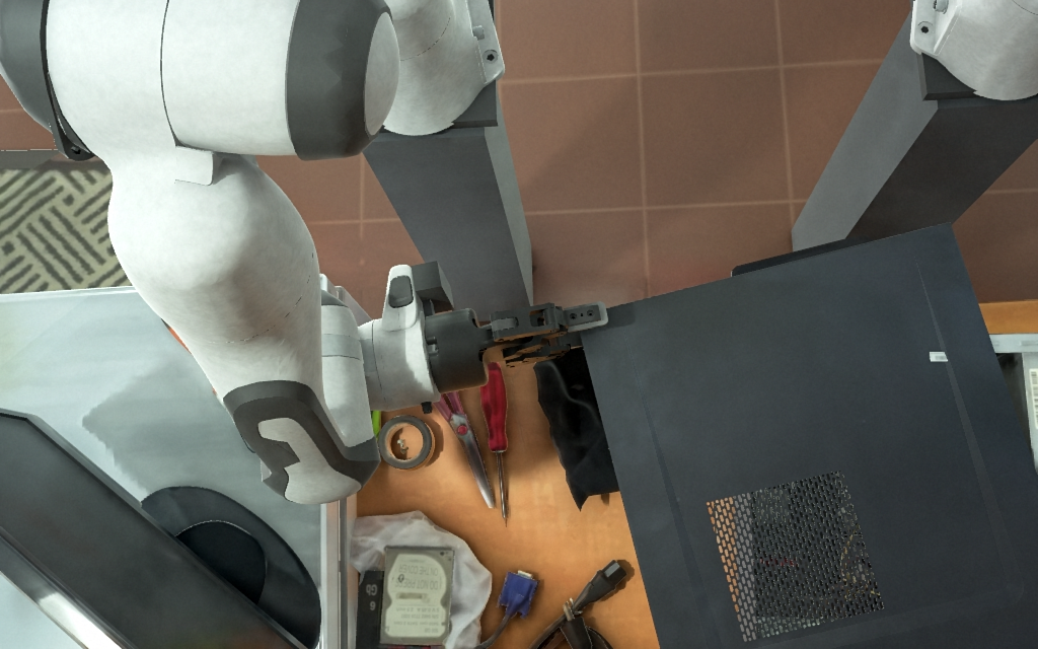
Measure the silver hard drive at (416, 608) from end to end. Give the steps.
Real size ≈ 9.8 cm
Edges: (414, 644), (420, 548)
Apparent size = √((420 − 414)² + (644 − 548)²) = 96 px
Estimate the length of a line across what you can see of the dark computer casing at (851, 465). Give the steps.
Real size ≈ 36.3 cm
Edges: (628, 523), (1019, 423)
Apparent size = √((1019 − 628)² + (523 − 423)²) = 404 px
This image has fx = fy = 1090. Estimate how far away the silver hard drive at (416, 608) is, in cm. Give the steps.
Distance from the camera = focal length × real size ÷ apparent size = 1090 × 9.8 ÷ 96 = 111.3 cm
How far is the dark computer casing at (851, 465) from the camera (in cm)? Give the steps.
Distance from the camera = focal length × real size ÷ apparent size = 1090 × 36.3 ÷ 404 = 97.9 cm
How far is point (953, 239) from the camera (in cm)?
102.2
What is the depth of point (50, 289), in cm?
211.6
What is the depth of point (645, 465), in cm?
100.3
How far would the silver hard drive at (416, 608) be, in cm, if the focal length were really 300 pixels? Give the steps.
Distance from the camera = focal length × real size ÷ apparent size = 300 × 9.8 ÷ 96 = 30.6 cm
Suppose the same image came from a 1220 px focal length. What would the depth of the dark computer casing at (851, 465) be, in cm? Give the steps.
Distance from the camera = focal length × real size ÷ apparent size = 1220 × 36.3 ÷ 404 = 109.6 cm
